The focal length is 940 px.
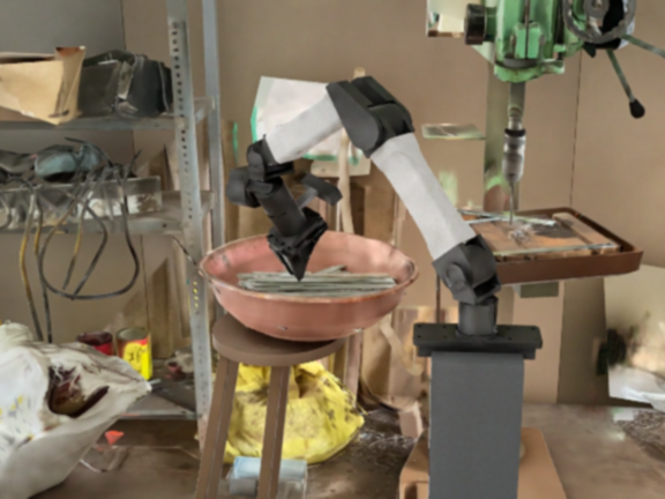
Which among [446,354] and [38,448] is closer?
[446,354]

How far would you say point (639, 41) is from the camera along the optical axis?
5.981 feet

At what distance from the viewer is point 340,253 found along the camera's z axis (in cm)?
208.3

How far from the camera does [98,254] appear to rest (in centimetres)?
248.6

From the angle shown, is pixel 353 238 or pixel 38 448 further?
pixel 38 448

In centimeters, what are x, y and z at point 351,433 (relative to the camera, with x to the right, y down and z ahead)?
(5.4, 51.9, 265.8)

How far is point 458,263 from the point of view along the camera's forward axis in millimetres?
1417

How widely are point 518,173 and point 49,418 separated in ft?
4.083

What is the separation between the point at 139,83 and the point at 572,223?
3.630 feet

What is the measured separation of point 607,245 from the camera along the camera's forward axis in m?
1.906

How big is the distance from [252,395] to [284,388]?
0.649 meters

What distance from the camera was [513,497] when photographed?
1.480 meters

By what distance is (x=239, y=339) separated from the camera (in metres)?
1.855

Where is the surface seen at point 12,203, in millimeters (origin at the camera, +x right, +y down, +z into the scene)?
(-806, -115, 2407)

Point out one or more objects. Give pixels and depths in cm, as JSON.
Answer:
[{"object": "drill handwheel", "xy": [597, 9], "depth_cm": 175.7}, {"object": "drill press work tray", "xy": [580, 229], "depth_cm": 202.3}, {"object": "white sack", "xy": [52, 397], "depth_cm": 237.2}]

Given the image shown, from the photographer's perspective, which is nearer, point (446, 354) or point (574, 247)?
point (446, 354)

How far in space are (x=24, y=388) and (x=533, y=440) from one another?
1356 mm

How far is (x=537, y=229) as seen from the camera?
2027 millimetres
